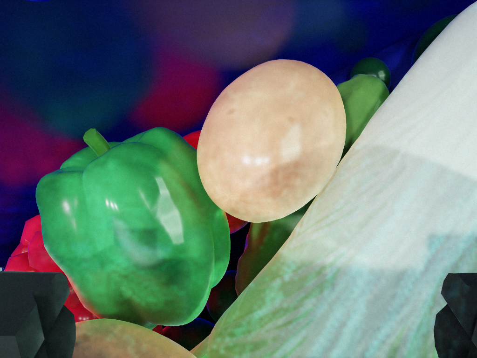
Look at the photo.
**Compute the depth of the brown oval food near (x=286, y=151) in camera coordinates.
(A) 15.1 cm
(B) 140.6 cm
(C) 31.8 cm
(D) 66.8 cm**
A

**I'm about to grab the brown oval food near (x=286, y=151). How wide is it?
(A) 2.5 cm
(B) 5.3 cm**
B

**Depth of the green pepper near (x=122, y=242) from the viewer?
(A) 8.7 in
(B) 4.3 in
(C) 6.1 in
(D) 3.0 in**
C

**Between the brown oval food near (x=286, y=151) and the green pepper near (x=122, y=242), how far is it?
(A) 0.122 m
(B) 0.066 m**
B

